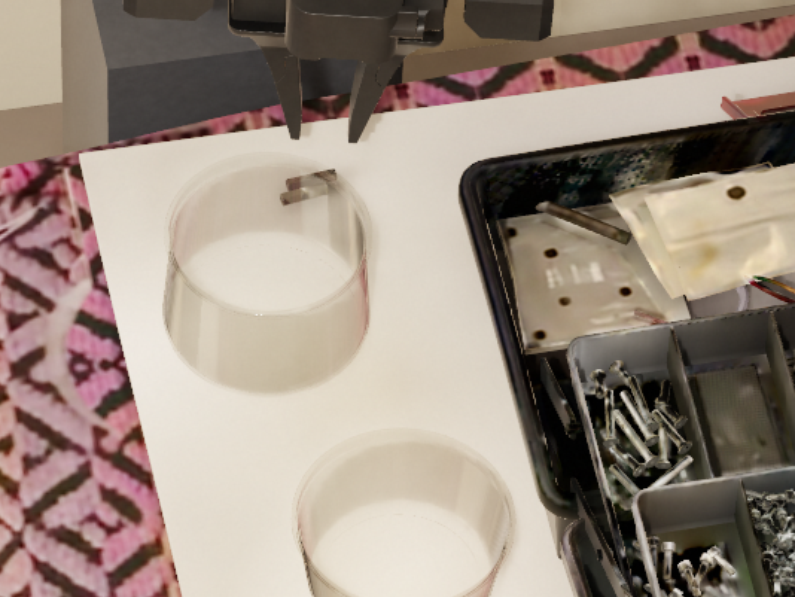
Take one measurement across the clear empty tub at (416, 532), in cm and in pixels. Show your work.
True size ≈ 9.3 cm
Opposite edges: (294, 540), (513, 540)
Apparent size = 513 - 294 = 219 px
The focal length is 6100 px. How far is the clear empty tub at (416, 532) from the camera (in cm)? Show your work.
Distance = focal length * true size / apparent size = 6100 * 9.3 / 219 = 259.0 cm
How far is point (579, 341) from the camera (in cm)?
257.5
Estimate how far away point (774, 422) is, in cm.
258.9
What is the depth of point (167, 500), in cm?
264.5
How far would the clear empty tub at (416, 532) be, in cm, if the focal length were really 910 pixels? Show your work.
Distance = focal length * true size / apparent size = 910 * 9.3 / 219 = 38.6 cm
